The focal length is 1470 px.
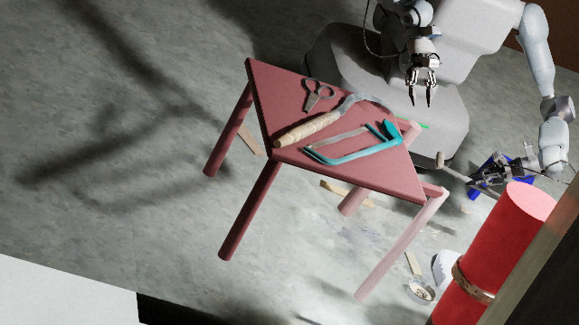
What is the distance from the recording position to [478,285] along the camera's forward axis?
14.684 feet

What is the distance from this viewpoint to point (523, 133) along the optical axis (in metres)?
6.311

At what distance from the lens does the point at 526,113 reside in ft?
21.370

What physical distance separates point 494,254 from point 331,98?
733mm

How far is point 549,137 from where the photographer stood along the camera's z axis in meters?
5.011

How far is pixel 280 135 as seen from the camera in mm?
4325

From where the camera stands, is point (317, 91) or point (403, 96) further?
point (403, 96)

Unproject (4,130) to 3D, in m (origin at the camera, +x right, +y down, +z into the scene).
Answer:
(-0.878, -0.099, 4.508)

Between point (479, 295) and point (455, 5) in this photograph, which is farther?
point (455, 5)

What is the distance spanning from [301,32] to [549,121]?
1394 millimetres

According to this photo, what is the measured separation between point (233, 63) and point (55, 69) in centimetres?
86.8

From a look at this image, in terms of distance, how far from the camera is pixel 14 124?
14.969 ft

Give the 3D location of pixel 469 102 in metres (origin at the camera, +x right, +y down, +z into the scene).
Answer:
(0.774, -0.259, 6.321)

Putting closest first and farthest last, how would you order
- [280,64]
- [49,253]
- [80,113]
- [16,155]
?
[49,253] → [16,155] → [80,113] → [280,64]

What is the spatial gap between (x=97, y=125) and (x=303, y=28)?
1.621 meters

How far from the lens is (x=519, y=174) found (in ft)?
16.193

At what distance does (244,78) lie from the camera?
5.545 meters
